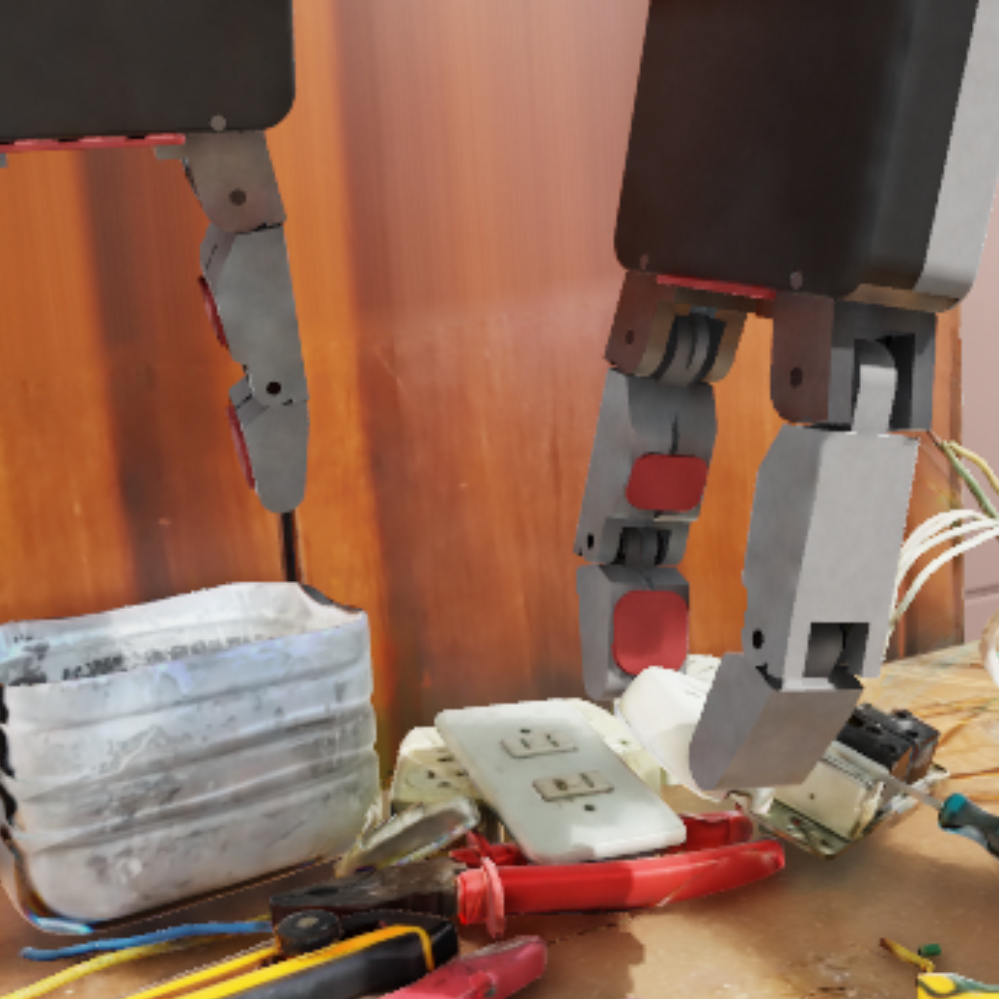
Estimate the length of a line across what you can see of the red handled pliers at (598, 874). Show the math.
Physical size: about 20.4 cm
Edge pixels: (269, 899), (784, 861)
Size in the image = sqrt((784 - 269)^2 + (899 - 861)^2) = 516 px
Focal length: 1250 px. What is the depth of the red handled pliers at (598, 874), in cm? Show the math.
Distance = focal length * physical size / size in the image = 1250 * 20.4 / 516 = 49.4 cm
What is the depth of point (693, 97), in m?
0.409
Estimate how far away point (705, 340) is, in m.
0.443
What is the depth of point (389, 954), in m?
0.428
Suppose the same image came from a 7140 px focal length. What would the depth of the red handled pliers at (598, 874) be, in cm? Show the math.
Distance = focal length * physical size / size in the image = 7140 * 20.4 / 516 = 282.3 cm
